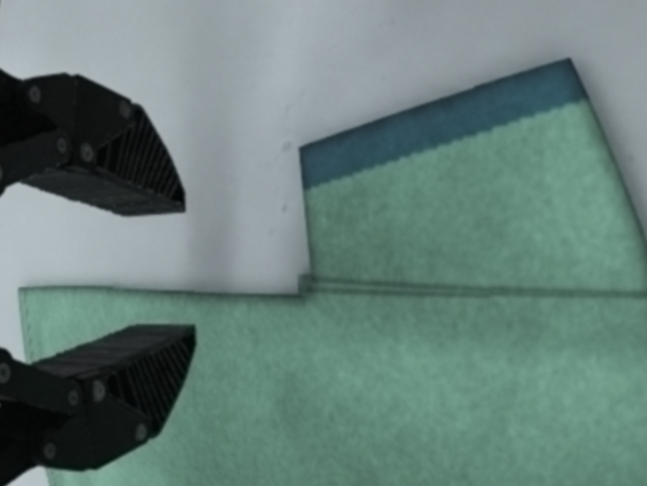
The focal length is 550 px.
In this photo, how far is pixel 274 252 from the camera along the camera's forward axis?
0.213 metres

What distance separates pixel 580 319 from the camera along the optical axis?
0.139m

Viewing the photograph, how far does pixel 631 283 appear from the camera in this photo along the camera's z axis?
5.13 inches

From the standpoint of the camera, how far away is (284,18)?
0.208m

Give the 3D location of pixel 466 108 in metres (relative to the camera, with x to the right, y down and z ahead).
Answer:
(0.043, -0.041, 0.158)

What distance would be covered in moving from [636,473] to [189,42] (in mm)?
252

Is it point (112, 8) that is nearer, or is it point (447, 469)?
point (447, 469)

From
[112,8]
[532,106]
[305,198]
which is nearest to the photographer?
[532,106]

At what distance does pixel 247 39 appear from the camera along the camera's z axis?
0.724 feet

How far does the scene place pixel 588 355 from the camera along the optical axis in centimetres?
13.8

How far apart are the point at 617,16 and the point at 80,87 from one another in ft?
0.492

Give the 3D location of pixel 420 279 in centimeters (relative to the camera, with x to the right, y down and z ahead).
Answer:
(3.0, 1.2, 17.0)

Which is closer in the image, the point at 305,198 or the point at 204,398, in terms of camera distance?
the point at 305,198

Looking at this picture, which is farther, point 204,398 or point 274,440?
point 204,398

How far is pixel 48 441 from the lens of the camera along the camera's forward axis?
0.348 feet

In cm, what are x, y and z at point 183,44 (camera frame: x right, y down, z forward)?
(-6.9, -9.6, 24.8)

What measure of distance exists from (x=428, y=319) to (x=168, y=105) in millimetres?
166

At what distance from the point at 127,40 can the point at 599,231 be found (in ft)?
0.854

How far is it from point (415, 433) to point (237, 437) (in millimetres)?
87

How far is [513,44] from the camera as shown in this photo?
152mm

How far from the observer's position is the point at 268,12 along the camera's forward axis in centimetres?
21.3

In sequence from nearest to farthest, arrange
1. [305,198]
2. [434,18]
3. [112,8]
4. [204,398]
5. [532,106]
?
[532,106] < [434,18] < [305,198] < [204,398] < [112,8]

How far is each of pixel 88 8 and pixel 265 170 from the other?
0.203 m
